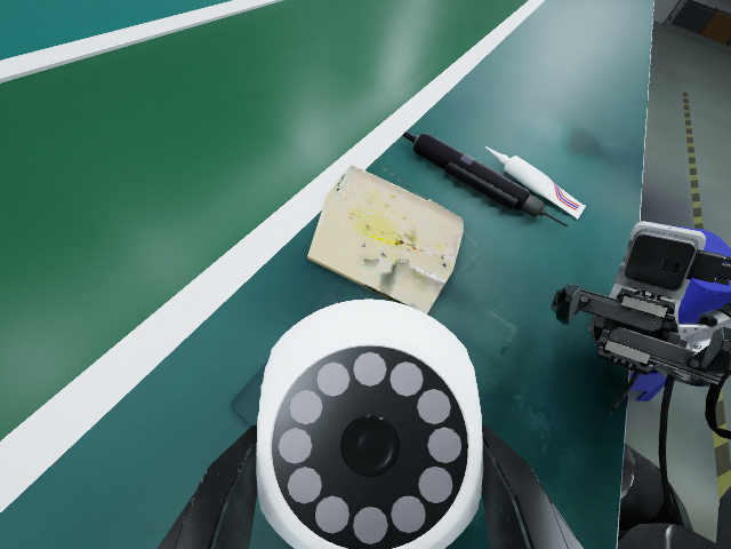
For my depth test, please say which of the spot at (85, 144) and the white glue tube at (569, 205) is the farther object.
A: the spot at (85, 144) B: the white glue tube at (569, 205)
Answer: B
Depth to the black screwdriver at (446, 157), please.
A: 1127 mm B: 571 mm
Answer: B
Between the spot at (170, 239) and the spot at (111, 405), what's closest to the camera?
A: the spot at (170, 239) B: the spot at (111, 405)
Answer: B
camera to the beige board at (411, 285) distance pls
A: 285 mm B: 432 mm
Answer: B
